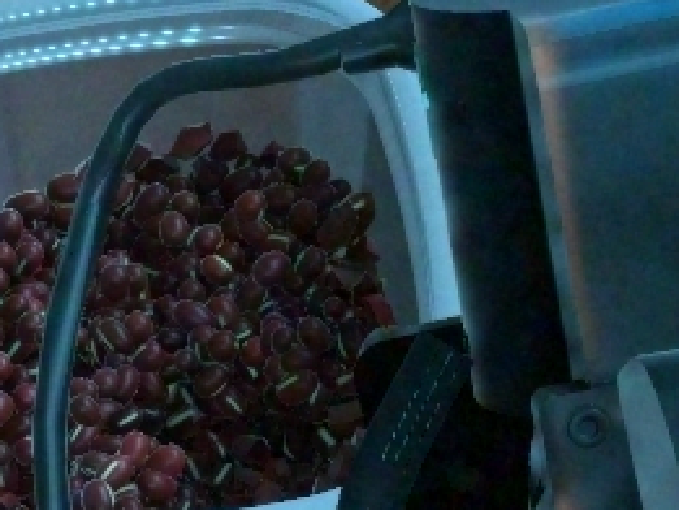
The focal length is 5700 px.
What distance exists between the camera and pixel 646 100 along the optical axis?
0.759 meters

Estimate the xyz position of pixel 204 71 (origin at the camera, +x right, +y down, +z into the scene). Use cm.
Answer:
(-2.2, -2.9, 90.8)

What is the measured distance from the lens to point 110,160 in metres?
0.917

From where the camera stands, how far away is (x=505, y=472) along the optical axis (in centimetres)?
89.8

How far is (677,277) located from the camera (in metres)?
0.763

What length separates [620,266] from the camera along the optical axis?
76.2 cm

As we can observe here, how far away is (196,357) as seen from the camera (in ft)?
3.618

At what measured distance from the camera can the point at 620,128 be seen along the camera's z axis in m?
0.759

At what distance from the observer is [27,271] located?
1.121 m

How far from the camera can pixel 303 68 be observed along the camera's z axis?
2.955ft
